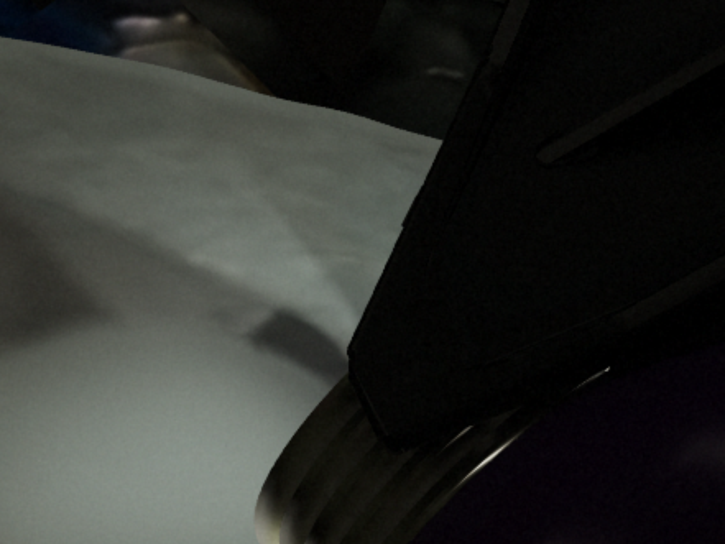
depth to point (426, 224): 327 mm
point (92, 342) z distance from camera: 829 mm
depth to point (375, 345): 323 mm
